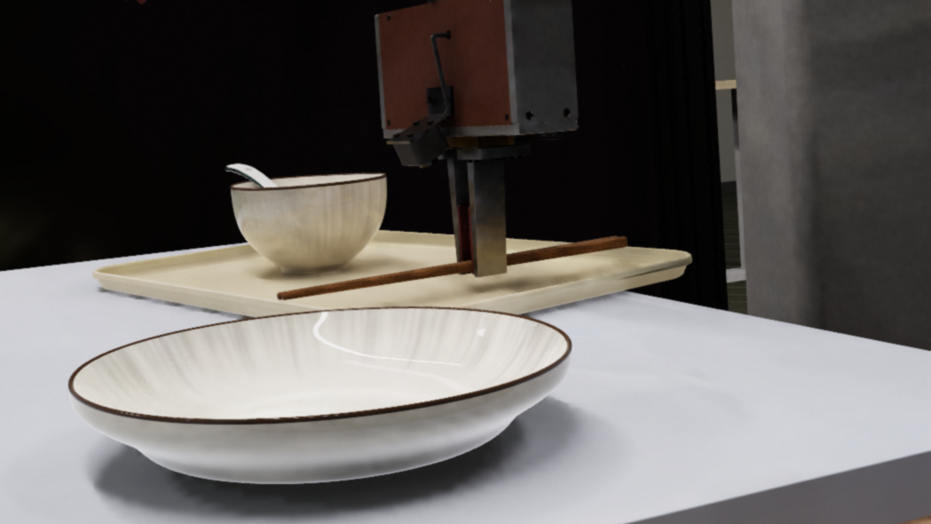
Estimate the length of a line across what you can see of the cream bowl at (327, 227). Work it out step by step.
Actual size ~ 10.4 cm
Opposite edges: (239, 228), (382, 220)
Size in pixels = sqrt((382 - 239)**2 + (228 - 220)**2) = 143 px
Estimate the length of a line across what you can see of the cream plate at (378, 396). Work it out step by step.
Actual size ~ 16.0 cm
Opposite edges: (79, 416), (566, 375)
Size in pixels = sqrt((566 - 79)**2 + (416 - 375)**2) = 489 px
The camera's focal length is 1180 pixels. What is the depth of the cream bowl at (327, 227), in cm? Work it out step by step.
Distance = focal length * actual size / size in pixels = 1180 * 10.4 / 143 = 85.8 cm
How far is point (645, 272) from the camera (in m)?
0.713
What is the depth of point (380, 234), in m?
1.018
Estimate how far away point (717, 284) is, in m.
2.039
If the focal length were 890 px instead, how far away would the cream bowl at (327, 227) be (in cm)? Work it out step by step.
Distance = focal length * actual size / size in pixels = 890 * 10.4 / 143 = 64.7 cm
